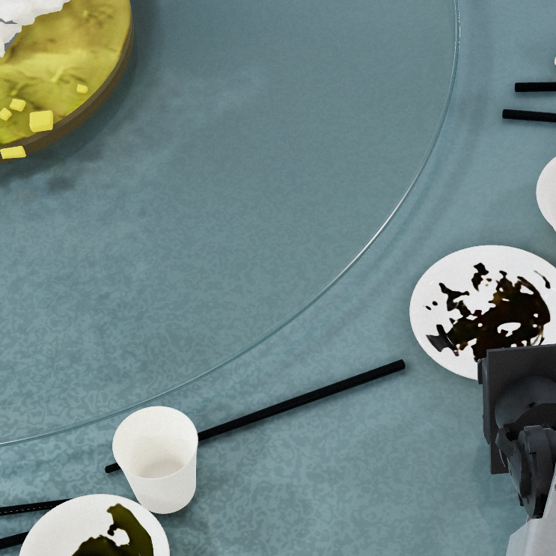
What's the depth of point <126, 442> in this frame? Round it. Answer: 1.4 m.
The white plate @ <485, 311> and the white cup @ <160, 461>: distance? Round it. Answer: 0.3 m.
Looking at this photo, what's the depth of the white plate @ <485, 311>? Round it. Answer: 1.5 m.
